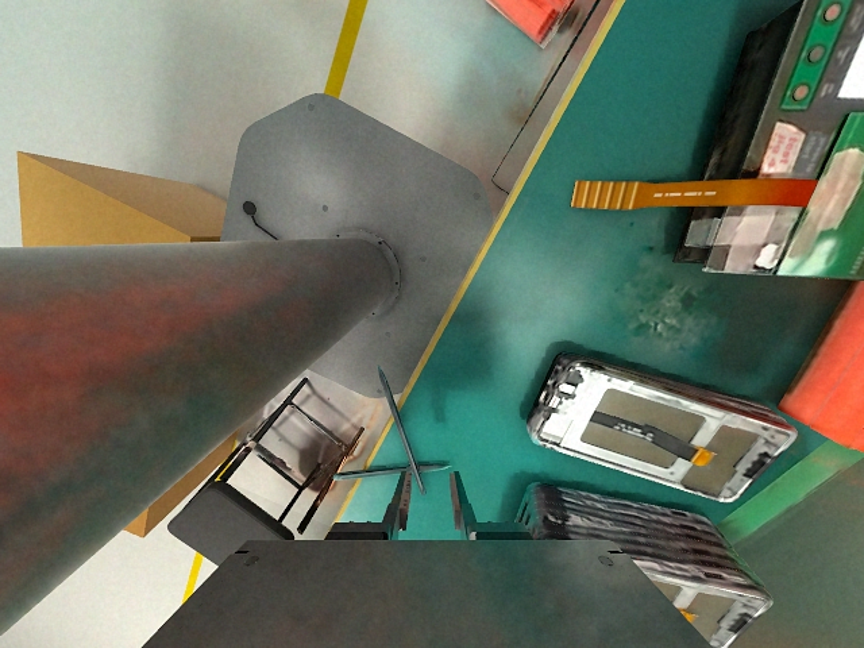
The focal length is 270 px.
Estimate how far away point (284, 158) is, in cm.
53.2
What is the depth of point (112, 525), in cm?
12.1
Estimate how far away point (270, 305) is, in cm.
21.3
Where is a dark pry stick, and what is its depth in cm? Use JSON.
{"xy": [420, 482], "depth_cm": 25.1}
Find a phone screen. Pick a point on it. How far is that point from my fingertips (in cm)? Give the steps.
Where the fingertips would meet: at (430, 480), depth ≈ 19.2 cm
Phone screen: at (656, 423), depth ≈ 19.3 cm
Forward = object depth - fingertip depth = 19.3 - 19.2 = 0.1 cm
Right of the fingertips ≈ 16.4 cm
Down from the fingertips ≈ -4.1 cm
Distance = √(forward² + right² + down²) = √(0.1² + 16.4² + (-4.1)²) = 16.9 cm
